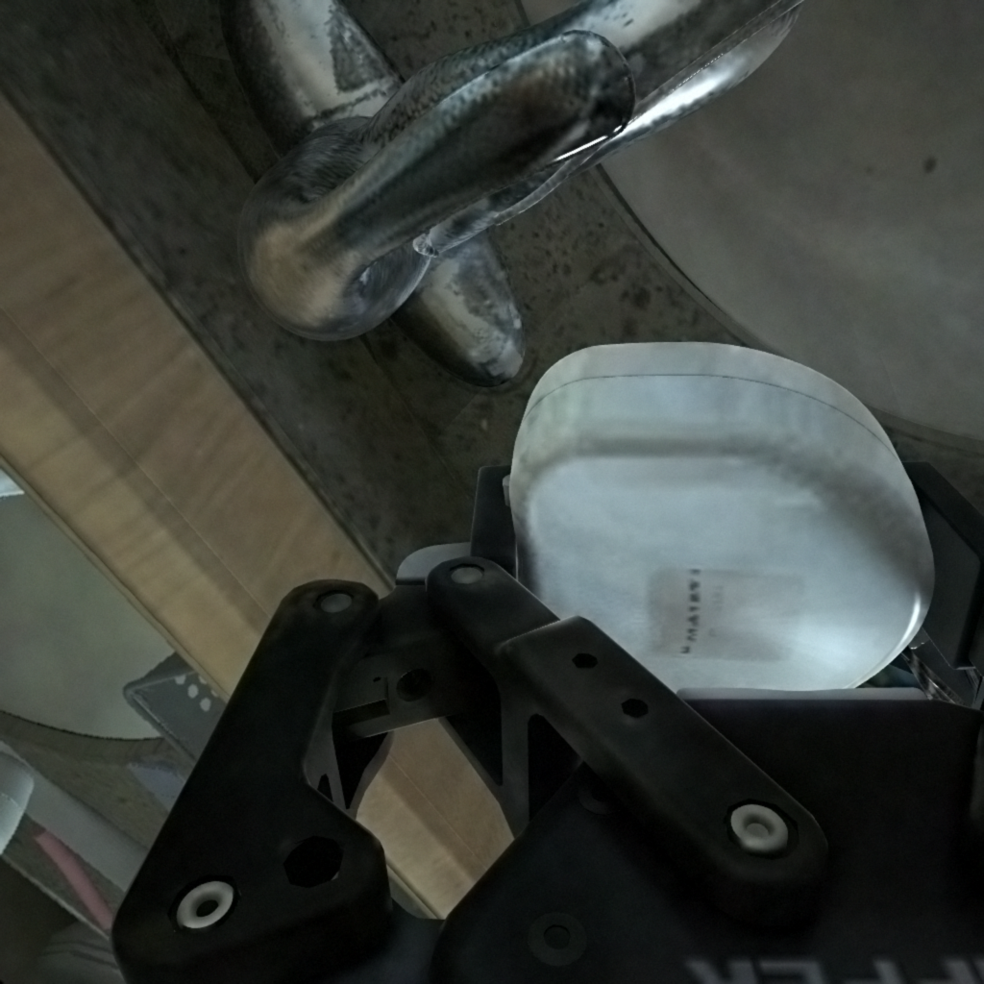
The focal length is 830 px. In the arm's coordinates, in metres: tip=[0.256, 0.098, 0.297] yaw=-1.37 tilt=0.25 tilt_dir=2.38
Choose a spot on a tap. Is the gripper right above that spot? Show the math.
Tap: at (363, 257)
Going straight down, the gripper lands at: (714, 167)
Gap right in the picture ≈ -0.075 m
Gap up in the picture ≈ 0.039 m (measured in the arm's xy plane; from this camera angle, the point appears below the landing spot)
Picture right, in the arm's axes = (cos(yaw), sin(yaw)) = (cos(-1.37), sin(-1.37)) = (0.199, -0.980)
Picture up, in the arm's axes = (-sin(yaw), cos(yaw)) = (0.980, 0.199)
Move = gap right × picture right + gap up × picture up = -0.075 × (0.199, -0.980) + 0.039 × (0.980, 0.199) = (0.023, 0.081) m
Goal = tip + move = (0.256, 0.098) + (0.023, 0.081) = (0.279, 0.179) m
Length of the move = √(0.023² + 0.081²) = 0.084 m
Lined up (within 0.02 m)? 0.084 ≥ 0.02, so no
